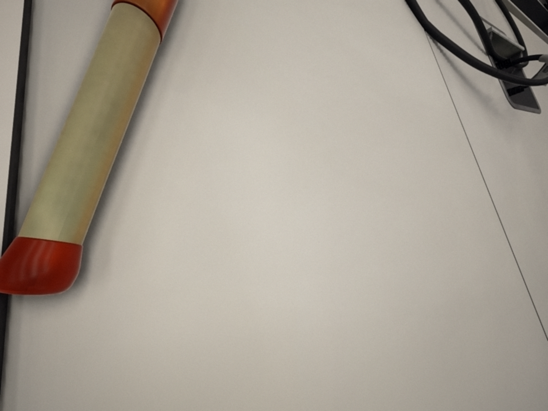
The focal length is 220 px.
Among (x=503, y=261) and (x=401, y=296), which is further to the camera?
(x=503, y=261)

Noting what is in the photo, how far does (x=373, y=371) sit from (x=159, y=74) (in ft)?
0.488

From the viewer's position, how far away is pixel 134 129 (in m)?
0.075

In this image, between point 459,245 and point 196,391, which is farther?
point 459,245

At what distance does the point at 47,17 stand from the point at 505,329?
28.8cm

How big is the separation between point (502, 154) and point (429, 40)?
0.144 metres

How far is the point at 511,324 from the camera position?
160mm

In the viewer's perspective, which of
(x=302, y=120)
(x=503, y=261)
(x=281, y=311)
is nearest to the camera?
(x=281, y=311)

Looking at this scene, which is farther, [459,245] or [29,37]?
[459,245]

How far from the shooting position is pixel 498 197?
204mm

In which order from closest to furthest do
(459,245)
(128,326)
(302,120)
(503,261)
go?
(128,326)
(302,120)
(459,245)
(503,261)

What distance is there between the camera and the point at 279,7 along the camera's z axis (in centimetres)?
12.6

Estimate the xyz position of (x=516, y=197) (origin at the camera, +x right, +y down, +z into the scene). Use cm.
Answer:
(24.8, -0.8, 22.6)

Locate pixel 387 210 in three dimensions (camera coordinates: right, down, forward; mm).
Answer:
(65, 3, 126)

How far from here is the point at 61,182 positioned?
52 millimetres

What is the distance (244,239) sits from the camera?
3.29 inches

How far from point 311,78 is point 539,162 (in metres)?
0.379

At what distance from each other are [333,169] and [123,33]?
9.5 cm

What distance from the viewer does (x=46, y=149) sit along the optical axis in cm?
6.3

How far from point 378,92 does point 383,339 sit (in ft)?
0.493

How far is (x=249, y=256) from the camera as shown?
0.271 ft

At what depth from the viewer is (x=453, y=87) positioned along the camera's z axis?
0.220m

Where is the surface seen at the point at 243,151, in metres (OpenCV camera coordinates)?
(-0.013, -0.023, 0.092)
